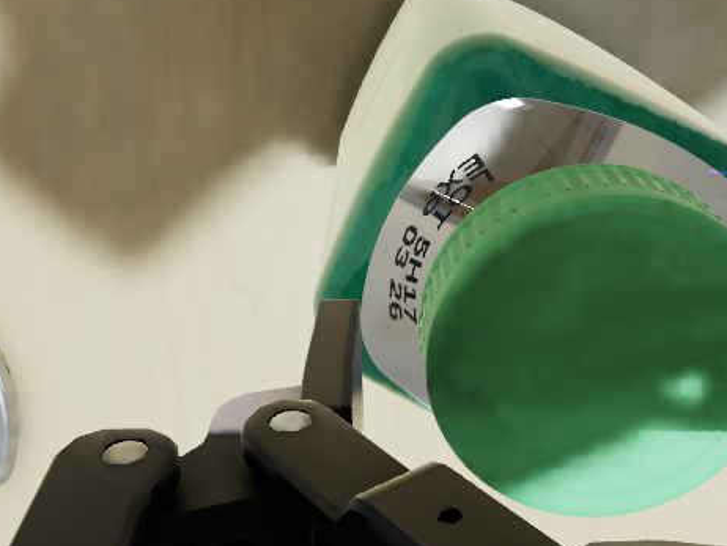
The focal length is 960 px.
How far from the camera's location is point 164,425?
1.250 ft

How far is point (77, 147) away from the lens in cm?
34.1

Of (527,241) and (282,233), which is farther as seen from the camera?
(282,233)

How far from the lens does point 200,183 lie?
34.5 cm

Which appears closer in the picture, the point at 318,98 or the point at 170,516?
the point at 170,516

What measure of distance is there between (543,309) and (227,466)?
5.8 centimetres

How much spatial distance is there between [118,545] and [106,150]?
0.870ft

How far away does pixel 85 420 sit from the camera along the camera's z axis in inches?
14.99

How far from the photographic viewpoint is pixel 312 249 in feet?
1.16

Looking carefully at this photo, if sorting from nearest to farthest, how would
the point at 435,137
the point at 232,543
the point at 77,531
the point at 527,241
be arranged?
the point at 77,531 → the point at 232,543 → the point at 527,241 → the point at 435,137

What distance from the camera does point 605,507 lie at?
0.16 m

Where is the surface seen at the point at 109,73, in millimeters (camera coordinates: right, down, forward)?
(-88, -69, 331)

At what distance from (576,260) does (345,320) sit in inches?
1.45

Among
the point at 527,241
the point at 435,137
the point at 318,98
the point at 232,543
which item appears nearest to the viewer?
the point at 232,543

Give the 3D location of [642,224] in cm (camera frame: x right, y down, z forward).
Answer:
(4.2, -0.7, 14.4)

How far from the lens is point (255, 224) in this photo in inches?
13.79

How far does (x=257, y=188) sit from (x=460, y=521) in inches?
10.46

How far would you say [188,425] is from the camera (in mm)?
381

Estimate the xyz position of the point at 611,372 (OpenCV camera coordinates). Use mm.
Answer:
(40, 16, 153)

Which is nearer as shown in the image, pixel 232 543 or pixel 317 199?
pixel 232 543

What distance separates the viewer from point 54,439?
0.38 metres

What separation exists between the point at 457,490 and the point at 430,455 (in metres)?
0.30
